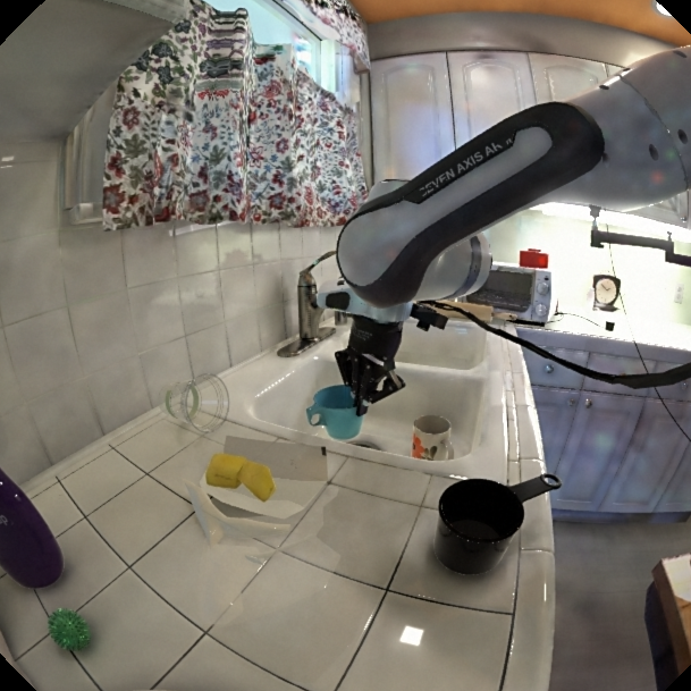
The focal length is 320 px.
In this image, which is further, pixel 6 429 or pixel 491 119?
pixel 491 119

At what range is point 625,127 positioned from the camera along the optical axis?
11.6 centimetres

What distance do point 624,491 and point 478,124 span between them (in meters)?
1.739

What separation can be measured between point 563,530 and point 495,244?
1.459 m

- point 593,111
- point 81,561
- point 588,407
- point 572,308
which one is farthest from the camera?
point 572,308

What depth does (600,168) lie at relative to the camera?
0.136 metres

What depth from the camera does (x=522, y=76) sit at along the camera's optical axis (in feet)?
2.905

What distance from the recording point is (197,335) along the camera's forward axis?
593 mm

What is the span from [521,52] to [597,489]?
197.0cm

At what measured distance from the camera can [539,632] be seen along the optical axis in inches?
5.64

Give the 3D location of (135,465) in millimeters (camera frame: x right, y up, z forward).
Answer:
(-300, -170, 366)

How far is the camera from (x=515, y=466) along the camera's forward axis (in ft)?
1.156

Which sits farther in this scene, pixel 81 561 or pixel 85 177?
pixel 85 177

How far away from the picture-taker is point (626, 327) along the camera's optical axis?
986 mm

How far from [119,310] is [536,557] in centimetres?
63.8

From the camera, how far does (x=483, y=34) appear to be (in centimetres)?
88.3

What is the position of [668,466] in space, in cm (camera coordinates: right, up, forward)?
(140.5, -52.4, 80.1)
